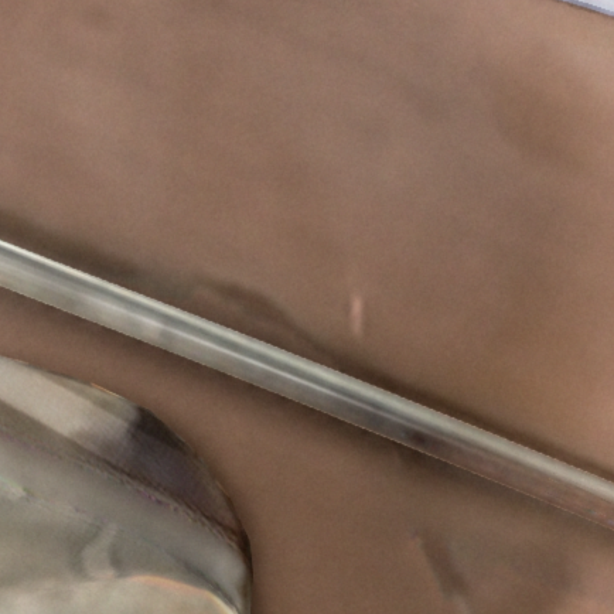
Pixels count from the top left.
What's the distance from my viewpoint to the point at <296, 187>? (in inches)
~4.4 inches
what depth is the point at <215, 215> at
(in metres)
~0.112 metres
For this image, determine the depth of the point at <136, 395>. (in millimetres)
~106 millimetres
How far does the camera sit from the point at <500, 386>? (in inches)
~4.2 inches
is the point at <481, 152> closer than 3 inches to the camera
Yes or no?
no
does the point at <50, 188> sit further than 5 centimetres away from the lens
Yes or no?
yes
